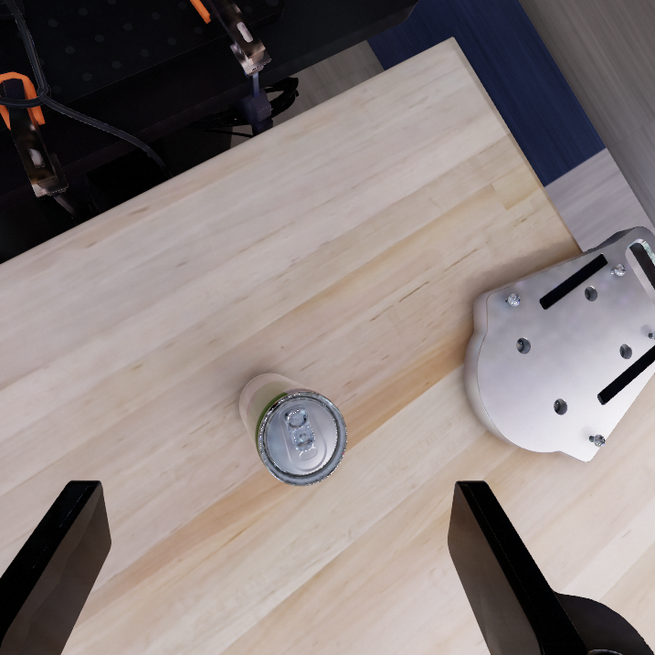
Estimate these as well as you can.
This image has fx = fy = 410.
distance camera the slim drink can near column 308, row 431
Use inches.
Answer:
It's about 9.6 in away.
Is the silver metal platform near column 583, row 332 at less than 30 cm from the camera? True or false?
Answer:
false
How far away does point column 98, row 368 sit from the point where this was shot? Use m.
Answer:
Roughly 0.329 m from the viewpoint.
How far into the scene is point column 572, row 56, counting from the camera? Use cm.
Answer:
Maybe 143.8 cm.
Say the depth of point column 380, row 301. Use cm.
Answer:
That's 40.3 cm.
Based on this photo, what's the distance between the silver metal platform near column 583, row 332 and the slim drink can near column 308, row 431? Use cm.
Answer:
Roughly 33.7 cm.
